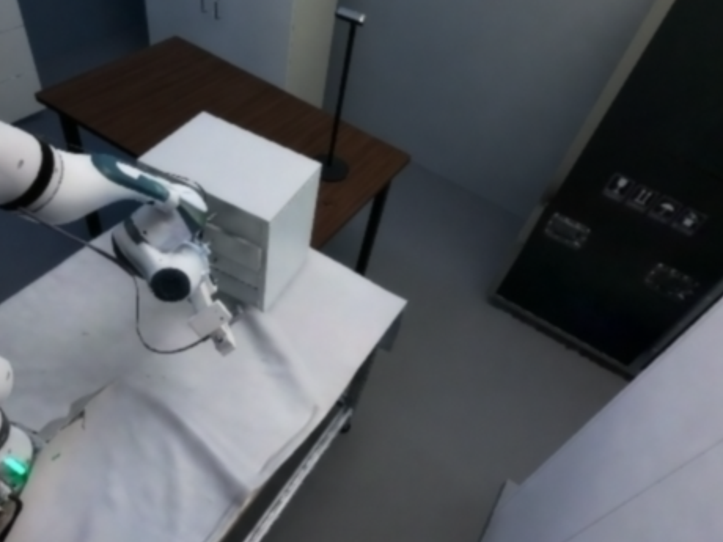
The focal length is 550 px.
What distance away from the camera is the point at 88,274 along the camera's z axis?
1.451 meters

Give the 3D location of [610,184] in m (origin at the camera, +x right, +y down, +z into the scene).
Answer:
(0.920, -0.318, 2.034)

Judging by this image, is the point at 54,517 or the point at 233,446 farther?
the point at 233,446

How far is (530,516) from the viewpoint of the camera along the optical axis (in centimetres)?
147.6

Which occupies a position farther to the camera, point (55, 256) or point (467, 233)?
point (467, 233)

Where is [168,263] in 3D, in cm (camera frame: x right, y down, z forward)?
(-34.6, -1.3, 98.1)

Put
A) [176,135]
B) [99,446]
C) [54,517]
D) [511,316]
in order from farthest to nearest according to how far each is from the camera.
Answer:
[511,316] → [176,135] → [99,446] → [54,517]

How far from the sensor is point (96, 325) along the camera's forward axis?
1.350m

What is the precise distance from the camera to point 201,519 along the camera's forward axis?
1.092m

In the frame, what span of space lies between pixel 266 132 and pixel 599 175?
4.100 ft

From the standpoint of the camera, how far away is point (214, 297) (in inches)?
58.06

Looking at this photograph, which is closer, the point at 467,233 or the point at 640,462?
the point at 640,462

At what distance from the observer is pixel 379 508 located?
6.293 ft

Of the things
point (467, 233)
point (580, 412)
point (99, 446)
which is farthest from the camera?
point (467, 233)

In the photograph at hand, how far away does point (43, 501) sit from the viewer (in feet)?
3.466

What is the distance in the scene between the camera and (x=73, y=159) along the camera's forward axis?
808 mm

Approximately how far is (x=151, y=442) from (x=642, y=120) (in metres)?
1.786

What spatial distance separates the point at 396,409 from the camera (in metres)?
2.200

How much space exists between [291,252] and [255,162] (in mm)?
256

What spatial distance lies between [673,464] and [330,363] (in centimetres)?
79.1

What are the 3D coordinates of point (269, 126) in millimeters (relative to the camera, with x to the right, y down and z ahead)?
(-351, -549, 2105)

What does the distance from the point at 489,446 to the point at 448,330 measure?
0.573 m

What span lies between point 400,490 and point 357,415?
0.330 meters
